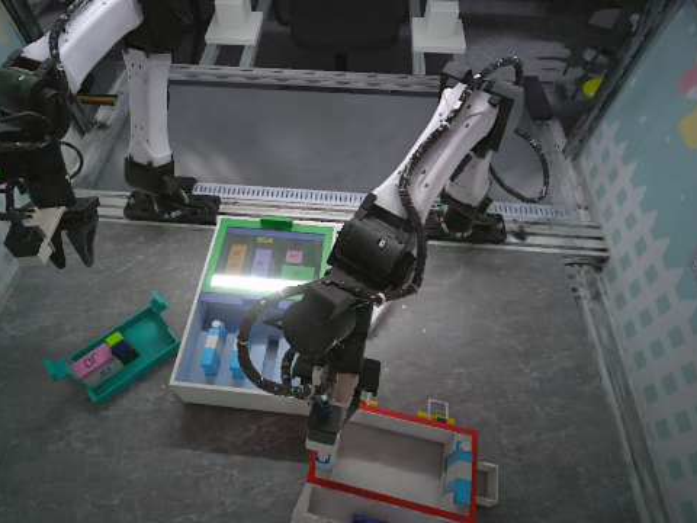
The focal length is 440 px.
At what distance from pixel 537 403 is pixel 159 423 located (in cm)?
62.7

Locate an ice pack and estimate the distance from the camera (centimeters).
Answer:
(456, 484), 60.8 centimeters

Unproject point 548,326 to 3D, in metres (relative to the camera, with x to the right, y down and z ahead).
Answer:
(0.366, 0.119, 0.846)

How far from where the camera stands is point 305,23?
1.91 m

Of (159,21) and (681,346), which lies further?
(681,346)

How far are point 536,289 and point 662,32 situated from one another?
0.51 meters

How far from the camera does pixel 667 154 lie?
805mm

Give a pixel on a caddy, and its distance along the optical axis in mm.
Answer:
(138, 363), 756 mm

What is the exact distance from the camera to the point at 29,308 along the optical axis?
0.81 metres

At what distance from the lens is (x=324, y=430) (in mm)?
435

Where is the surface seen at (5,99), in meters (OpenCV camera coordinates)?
(-0.431, -0.203, 0.531)

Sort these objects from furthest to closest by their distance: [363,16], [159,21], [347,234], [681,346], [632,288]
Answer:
[363,16] > [632,288] > [681,346] > [159,21] > [347,234]

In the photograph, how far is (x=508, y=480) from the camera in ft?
2.28

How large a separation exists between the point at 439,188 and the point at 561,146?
2.582ft

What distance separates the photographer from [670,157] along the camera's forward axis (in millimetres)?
798

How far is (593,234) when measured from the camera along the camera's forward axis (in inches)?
38.48

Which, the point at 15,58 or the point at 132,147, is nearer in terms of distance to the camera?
the point at 15,58

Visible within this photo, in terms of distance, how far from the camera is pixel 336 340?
1.429ft

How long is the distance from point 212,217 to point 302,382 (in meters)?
0.53
